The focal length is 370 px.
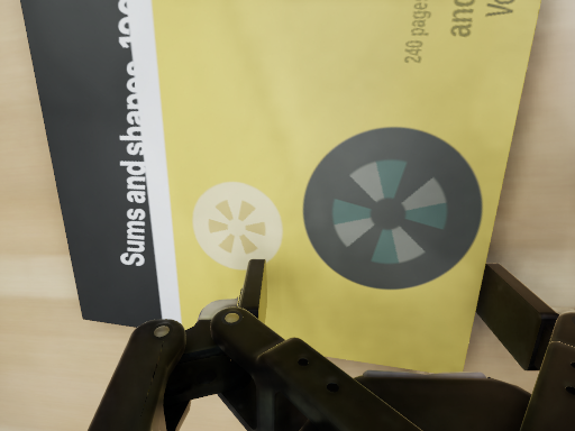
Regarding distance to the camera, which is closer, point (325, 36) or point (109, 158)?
point (325, 36)

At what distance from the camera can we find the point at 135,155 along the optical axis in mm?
159

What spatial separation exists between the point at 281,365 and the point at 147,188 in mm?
110

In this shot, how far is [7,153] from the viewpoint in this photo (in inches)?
7.30

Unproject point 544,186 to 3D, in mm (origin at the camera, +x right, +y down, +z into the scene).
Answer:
(96, -11, 139)

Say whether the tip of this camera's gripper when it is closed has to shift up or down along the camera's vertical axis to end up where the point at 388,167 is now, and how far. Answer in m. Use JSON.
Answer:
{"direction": "up", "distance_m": 0.040}

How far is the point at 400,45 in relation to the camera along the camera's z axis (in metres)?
0.125

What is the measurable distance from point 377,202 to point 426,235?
0.074 feet

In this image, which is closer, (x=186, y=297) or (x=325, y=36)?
(x=325, y=36)

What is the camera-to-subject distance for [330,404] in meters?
0.072

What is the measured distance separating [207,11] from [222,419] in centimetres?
20.6

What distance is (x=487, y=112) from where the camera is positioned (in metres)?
0.126

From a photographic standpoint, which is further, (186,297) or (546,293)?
(186,297)

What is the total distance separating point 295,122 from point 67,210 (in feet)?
0.384

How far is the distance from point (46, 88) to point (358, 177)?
0.446 feet

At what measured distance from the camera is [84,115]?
0.518 feet

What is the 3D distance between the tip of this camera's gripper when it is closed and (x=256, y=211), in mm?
54

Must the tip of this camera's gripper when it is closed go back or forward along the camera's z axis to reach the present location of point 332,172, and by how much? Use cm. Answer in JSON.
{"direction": "back", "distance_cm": 2.1}

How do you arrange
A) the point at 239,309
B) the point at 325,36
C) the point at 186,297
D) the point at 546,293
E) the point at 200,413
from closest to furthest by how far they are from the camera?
the point at 239,309 < the point at 325,36 < the point at 546,293 < the point at 186,297 < the point at 200,413

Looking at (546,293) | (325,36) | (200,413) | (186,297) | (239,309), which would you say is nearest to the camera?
(239,309)

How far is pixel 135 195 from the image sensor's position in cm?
16.6

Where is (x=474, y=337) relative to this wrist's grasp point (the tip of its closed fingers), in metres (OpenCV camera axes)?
(0.048, 0.031, 0.000)

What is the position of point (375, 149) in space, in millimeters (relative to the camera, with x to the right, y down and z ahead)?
(32, -24, 137)

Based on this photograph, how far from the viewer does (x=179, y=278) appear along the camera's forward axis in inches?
6.90

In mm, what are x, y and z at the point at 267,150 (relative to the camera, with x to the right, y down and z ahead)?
(-8, -25, 146)

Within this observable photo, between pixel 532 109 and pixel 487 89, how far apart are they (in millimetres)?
22

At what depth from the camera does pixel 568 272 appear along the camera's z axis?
5.78 inches
